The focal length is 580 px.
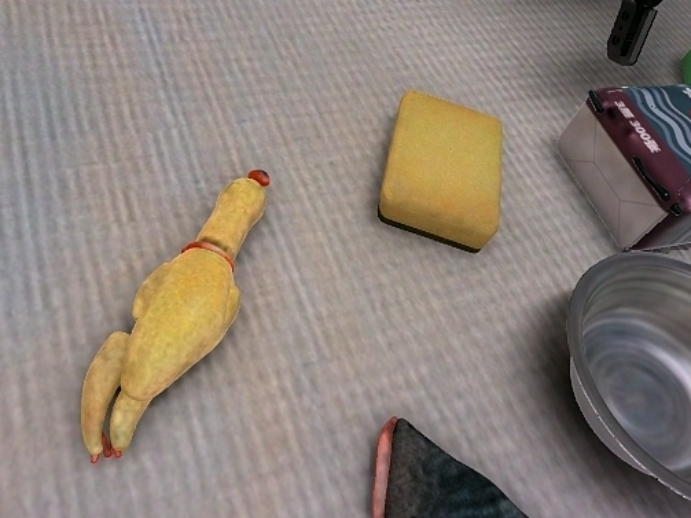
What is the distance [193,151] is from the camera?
345 millimetres

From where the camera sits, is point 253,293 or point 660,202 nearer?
point 253,293

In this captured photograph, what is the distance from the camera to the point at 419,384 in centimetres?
29.7

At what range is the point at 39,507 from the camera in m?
0.229

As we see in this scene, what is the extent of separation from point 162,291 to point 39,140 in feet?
0.462

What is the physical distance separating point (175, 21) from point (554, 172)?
0.947ft

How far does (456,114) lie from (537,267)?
0.109 metres

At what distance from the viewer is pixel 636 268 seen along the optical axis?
31.6 cm

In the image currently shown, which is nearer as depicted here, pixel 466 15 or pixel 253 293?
pixel 253 293

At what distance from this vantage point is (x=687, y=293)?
326 millimetres

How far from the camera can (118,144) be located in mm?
335

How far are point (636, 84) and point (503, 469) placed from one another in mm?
364

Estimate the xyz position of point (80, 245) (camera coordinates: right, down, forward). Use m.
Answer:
(-0.138, -0.007, 0.294)

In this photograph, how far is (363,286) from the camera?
0.321 m

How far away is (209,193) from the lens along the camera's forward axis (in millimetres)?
331

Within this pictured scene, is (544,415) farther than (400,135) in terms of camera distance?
No

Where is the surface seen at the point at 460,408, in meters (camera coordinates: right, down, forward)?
(0.058, 0.075, 0.295)
